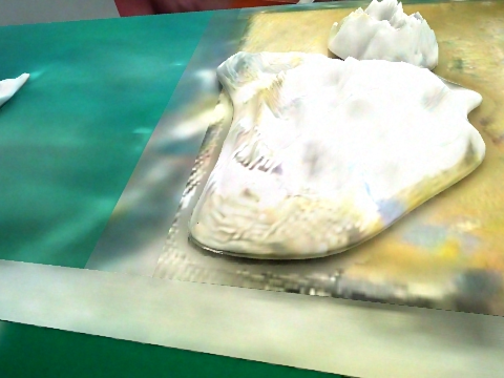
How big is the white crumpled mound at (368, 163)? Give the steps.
Actual size ≈ 16.3 cm
Opposite edges: (221, 149), (468, 174)
Apparent size = √((468 − 221)² + (174 − 149)²) = 248 px
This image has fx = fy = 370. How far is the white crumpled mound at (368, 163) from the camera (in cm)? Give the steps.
Depth = focal length × actual size / apparent size = 370 × 16.3 / 248 = 24.3 cm
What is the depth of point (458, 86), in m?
0.292
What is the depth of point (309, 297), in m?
0.205
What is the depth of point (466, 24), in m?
0.362
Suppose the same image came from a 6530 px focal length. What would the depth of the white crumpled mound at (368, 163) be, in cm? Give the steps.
Depth = focal length × actual size / apparent size = 6530 × 16.3 / 248 = 429.2 cm
